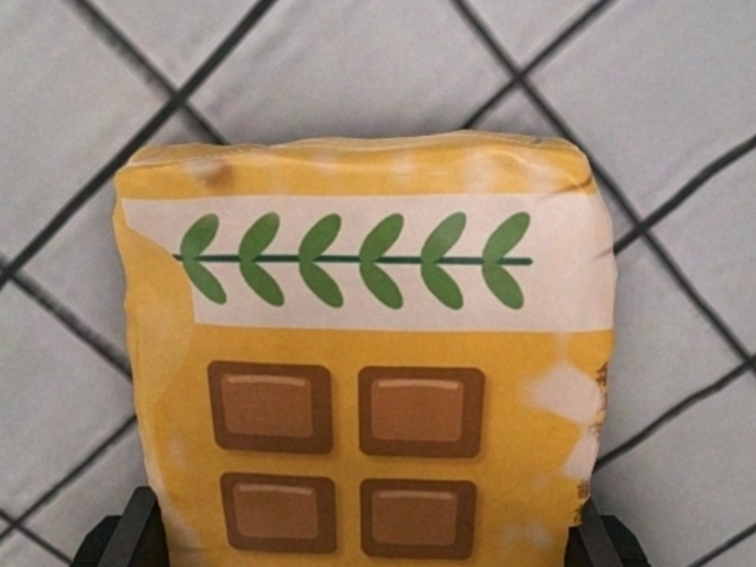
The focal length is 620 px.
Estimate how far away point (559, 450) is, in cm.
10.7
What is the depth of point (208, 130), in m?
0.110
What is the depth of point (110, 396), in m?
0.128
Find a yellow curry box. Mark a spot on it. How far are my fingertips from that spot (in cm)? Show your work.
Where the fingertips would meet: at (361, 512), depth ~ 13.0 cm
Yellow curry box: at (332, 541), depth ~ 11.5 cm
Ahead = object depth - fingertip depth = 11.5 - 13.0 = -1.5 cm
Right of the fingertips ~ -0.5 cm
Down from the fingertips ~ -0.1 cm
Total distance = sqrt(ahead**2 + right**2 + down**2) = sqrt((-1.5)**2 + (-0.5)**2 + (-0.1)**2) = 1.6 cm
